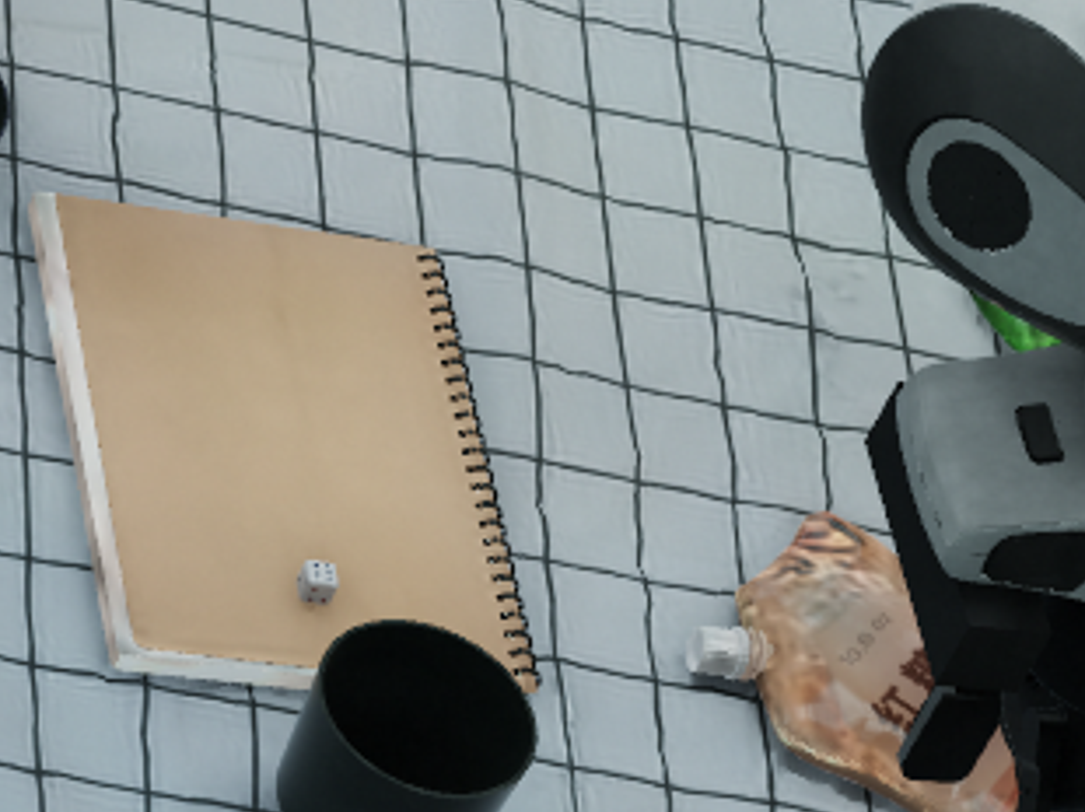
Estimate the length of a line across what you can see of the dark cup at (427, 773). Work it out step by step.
Physical size ≈ 7.1 cm
Edge pixels: (301, 710), (499, 809)
Apparent size = sqrt((499 - 301)^2 + (809 - 710)^2) = 221 px
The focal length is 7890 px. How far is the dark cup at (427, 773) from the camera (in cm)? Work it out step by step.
Distance = focal length * physical size / apparent size = 7890 * 7.1 / 221 = 253.5 cm
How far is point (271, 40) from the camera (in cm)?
283.1
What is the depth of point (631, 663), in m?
2.682
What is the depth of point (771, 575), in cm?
271.7
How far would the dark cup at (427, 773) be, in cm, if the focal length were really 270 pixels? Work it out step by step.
Distance = focal length * physical size / apparent size = 270 * 7.1 / 221 = 8.7 cm
